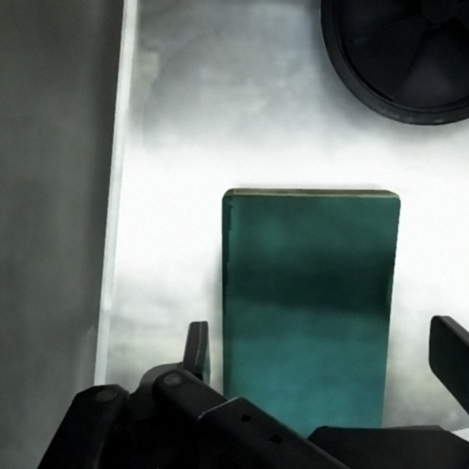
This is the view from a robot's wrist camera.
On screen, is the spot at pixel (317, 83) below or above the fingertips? In the photo, the spot at pixel (317, 83) is above the fingertips.
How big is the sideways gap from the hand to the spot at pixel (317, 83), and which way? Roughly 0.3 centimeters to the right for the spot at pixel (317, 83).
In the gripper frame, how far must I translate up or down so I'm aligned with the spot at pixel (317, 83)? Should be 10.1 centimeters up.
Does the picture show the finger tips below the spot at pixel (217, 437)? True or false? False.
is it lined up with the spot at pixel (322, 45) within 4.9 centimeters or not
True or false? False.
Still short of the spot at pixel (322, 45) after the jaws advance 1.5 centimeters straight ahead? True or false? True.
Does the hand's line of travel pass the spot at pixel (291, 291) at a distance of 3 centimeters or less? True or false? True.
